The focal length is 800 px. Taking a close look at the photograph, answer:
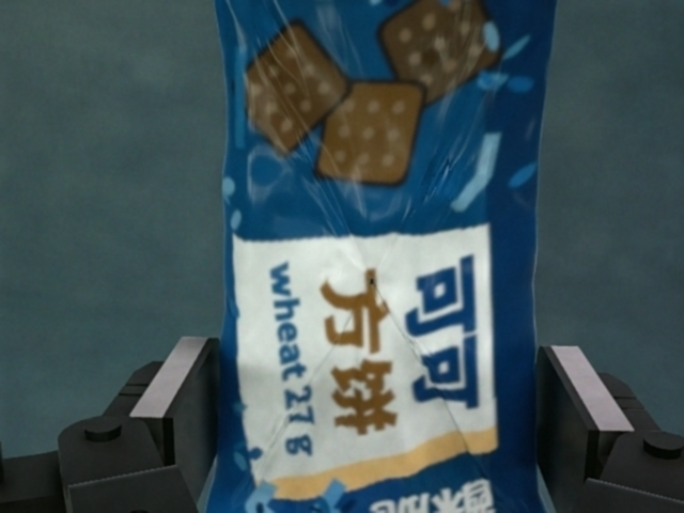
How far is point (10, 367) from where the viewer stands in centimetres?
24.2

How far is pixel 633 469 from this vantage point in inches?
4.02

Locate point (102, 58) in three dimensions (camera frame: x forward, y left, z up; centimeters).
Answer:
(24.7, 7.4, 6.1)

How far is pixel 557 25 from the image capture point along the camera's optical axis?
24.3cm

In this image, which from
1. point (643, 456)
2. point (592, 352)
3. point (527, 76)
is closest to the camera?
point (643, 456)

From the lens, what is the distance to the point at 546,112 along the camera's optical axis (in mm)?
242

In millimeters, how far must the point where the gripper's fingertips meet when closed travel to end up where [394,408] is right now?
13

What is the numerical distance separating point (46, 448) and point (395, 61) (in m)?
0.173

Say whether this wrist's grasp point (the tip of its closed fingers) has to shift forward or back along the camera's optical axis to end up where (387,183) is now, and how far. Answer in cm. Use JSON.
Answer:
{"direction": "back", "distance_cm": 2.3}

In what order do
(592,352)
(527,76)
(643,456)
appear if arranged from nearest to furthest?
1. (643,456)
2. (527,76)
3. (592,352)

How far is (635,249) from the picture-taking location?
0.782 feet

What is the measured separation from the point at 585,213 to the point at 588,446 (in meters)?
0.135

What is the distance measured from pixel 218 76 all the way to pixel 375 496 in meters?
0.147

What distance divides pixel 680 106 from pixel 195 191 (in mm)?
148

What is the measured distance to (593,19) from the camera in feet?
0.798

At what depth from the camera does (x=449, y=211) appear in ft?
0.422

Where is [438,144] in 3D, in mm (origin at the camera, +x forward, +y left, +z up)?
(129, -16, 18)

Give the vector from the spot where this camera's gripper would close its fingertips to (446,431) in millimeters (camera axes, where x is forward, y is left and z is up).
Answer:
(-10, -12, -5)

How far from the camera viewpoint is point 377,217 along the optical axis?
130 mm

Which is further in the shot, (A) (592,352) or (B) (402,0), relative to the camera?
(A) (592,352)

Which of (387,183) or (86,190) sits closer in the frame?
(387,183)

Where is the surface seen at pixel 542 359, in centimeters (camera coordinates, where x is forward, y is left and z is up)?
(14.7, -3.7, -1.9)

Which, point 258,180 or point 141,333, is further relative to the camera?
point 141,333

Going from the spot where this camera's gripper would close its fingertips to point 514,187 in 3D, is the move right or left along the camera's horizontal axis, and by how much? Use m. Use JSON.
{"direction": "right", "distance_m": 0.022}

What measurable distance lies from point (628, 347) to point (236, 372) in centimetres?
14.1

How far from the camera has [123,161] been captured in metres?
0.245
